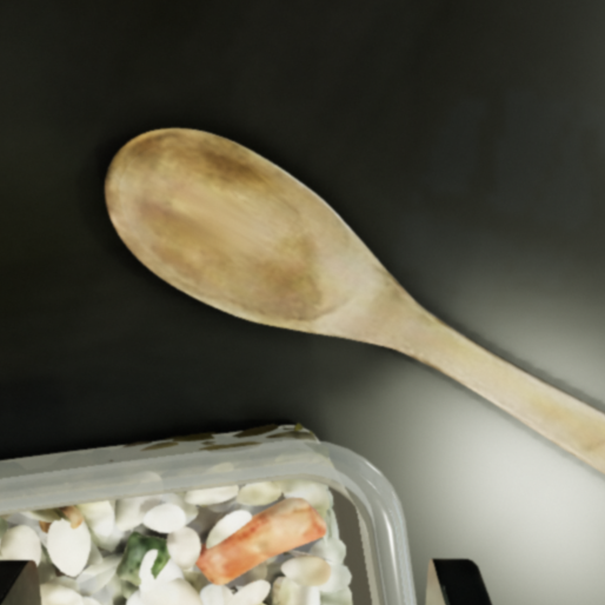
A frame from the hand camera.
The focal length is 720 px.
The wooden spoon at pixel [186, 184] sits 203 mm from the camera.
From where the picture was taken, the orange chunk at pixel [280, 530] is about 202 mm away.
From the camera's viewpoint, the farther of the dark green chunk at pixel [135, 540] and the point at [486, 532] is the point at [486, 532].
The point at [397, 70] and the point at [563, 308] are 87 mm apart.
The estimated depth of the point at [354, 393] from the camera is 229 mm.
